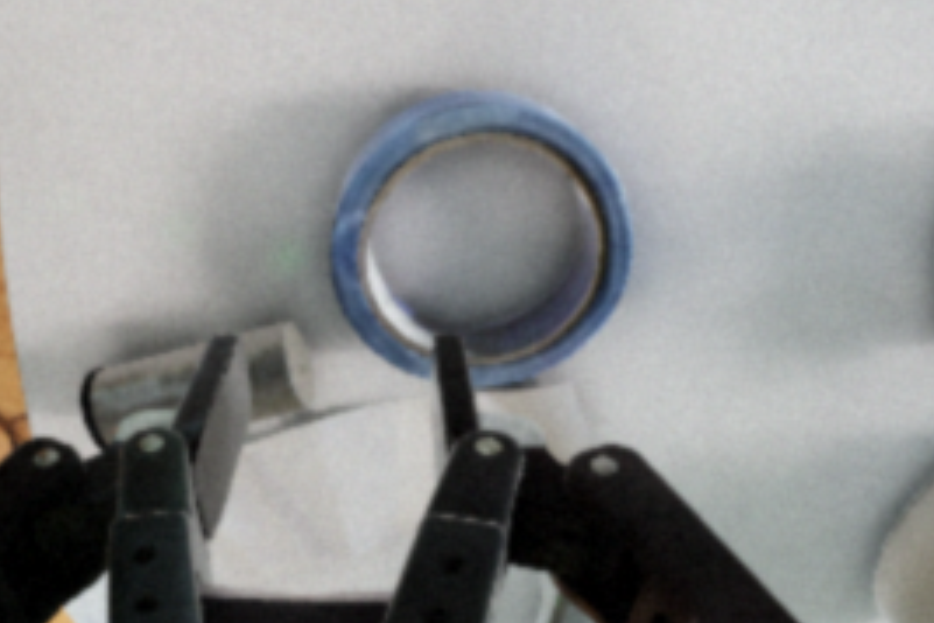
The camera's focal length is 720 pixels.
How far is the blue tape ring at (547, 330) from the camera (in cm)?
22.8
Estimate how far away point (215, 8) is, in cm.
21.8
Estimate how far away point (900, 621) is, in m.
0.28
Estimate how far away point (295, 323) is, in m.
0.26
